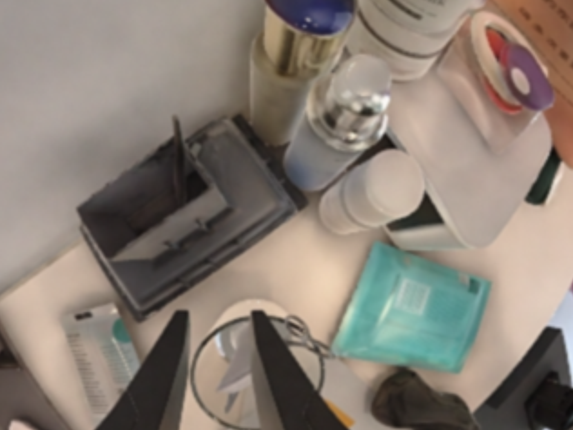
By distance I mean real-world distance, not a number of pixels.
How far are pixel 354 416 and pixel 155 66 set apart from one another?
0.33m

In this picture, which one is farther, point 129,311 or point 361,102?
point 129,311

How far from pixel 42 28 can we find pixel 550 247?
498 mm

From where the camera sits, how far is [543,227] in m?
0.32

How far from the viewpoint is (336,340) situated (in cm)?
26.2

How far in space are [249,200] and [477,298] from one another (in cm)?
25.0

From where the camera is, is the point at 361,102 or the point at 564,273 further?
the point at 564,273

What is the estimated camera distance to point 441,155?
0.620 feet

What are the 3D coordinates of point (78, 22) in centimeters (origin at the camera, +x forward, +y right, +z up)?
(8.2, -7.2, 6.9)

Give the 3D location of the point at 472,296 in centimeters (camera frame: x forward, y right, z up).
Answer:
(27.9, 18.7, -8.3)

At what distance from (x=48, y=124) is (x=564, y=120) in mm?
396

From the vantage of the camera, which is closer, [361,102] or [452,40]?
[361,102]

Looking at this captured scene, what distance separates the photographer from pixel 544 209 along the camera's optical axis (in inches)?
12.54

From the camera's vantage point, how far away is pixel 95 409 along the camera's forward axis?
8.73 inches

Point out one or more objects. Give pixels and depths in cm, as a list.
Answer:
- dark grey organizer [169,253]: 20.8 cm
- cosmetic bottle [343,133]: 15.7 cm
- purple rounded teardrop [530,84]: 16.0 cm
- thin dark rod [176,142]: 12.9 cm
- teal wipes packet [441,311]: 27.1 cm

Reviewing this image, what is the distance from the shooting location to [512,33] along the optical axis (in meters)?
0.18

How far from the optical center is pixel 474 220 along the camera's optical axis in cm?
18.8

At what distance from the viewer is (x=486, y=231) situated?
0.19 meters
